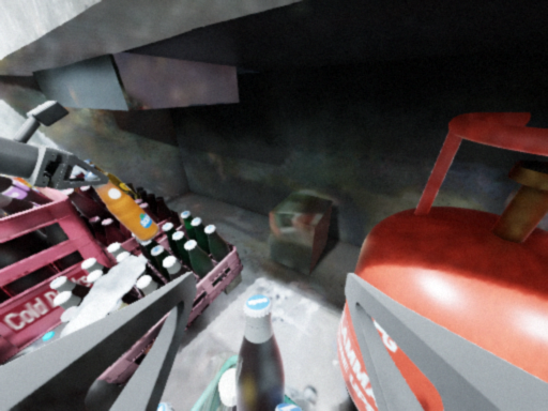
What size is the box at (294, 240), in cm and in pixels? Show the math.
Actual size ≈ 28.4 cm
Opposite edges: (288, 266), (306, 195)
Size in the image = √((306 − 288)² + (266 − 195)²) = 73 px
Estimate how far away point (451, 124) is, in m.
0.21
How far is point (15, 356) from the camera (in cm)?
50.2
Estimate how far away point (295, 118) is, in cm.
73.2
